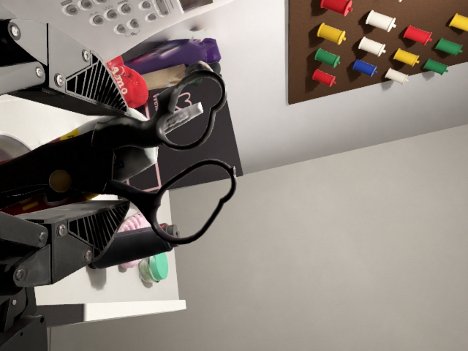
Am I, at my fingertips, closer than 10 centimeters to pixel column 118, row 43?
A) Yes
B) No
B) No
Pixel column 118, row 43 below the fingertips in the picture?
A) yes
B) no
B) no
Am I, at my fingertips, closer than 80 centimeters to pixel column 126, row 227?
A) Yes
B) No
A) Yes
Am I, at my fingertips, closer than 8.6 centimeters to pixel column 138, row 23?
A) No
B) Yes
A) No
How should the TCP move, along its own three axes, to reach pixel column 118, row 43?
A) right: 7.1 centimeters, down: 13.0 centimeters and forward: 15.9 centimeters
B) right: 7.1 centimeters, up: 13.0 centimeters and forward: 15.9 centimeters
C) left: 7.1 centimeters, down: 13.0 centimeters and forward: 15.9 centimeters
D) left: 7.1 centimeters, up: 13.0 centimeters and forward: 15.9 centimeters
D) left: 7.1 centimeters, up: 13.0 centimeters and forward: 15.9 centimeters
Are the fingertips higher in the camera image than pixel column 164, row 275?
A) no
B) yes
B) yes
